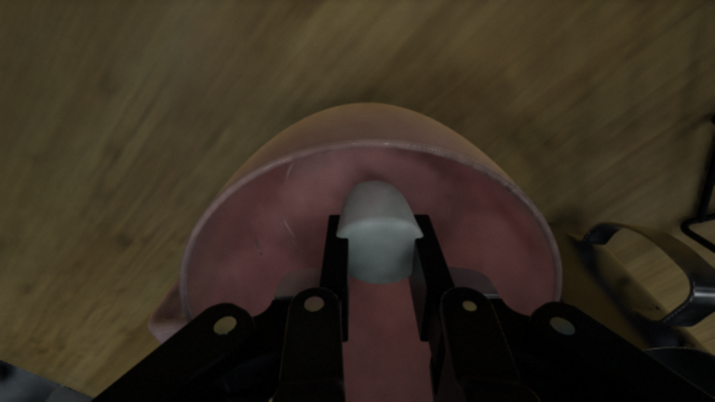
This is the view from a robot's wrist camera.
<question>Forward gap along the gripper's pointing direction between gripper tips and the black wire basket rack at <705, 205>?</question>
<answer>6.2 cm more.</answer>
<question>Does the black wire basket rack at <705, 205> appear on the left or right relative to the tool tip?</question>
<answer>right</answer>
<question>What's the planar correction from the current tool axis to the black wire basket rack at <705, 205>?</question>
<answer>The gripper should go 19.5 cm right and 2.0 cm down.</answer>
